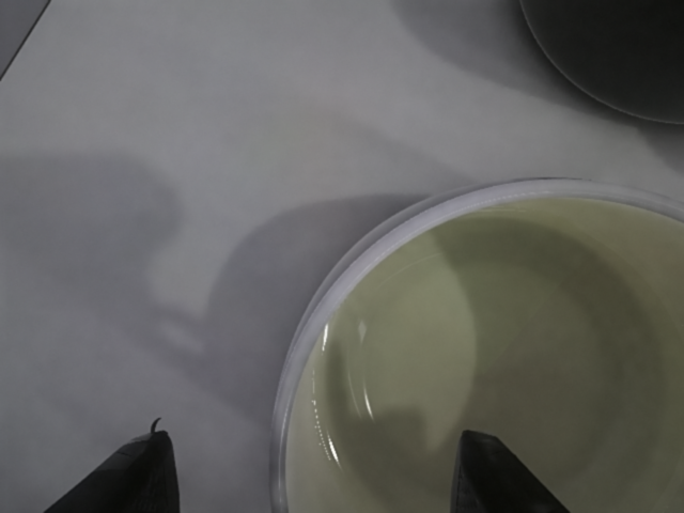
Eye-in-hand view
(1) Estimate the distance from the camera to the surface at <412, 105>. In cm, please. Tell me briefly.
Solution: 16.3 cm, roughly.
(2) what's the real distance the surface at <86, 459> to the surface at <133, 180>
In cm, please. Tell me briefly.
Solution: Close to 8.7 cm.
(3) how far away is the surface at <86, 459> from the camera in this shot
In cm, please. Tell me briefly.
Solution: The surface at <86, 459> sits about 17.4 cm away.
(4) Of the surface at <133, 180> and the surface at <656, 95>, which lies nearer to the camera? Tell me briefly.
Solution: That would be the surface at <656, 95>.
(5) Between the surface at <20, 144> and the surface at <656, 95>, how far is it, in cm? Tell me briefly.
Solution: That's roughly 18.3 cm.
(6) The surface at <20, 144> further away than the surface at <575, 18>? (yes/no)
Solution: Yes
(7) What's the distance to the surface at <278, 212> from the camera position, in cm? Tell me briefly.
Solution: The camera is 16.8 cm from the surface at <278, 212>.
